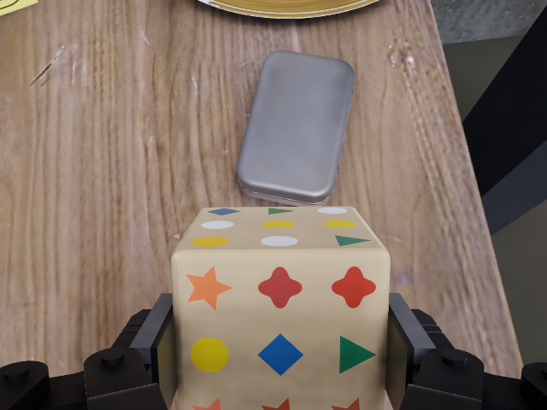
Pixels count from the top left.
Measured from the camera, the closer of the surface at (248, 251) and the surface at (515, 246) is the surface at (248, 251).
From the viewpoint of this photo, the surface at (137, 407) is 0.08 m away.
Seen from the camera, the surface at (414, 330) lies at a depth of 0.12 m.
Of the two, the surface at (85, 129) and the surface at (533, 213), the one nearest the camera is the surface at (85, 129).
